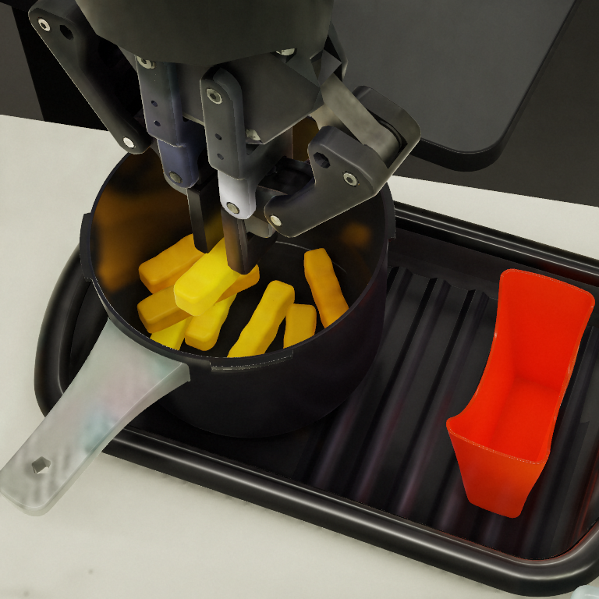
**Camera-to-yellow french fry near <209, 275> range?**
46.6 cm.

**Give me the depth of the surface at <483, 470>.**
49.0 cm.

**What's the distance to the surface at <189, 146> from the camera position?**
42.5 cm.

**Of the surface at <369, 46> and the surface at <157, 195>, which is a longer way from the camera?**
The surface at <369, 46>.

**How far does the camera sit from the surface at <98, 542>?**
53.0 cm.

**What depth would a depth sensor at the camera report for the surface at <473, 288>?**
58.7 cm.

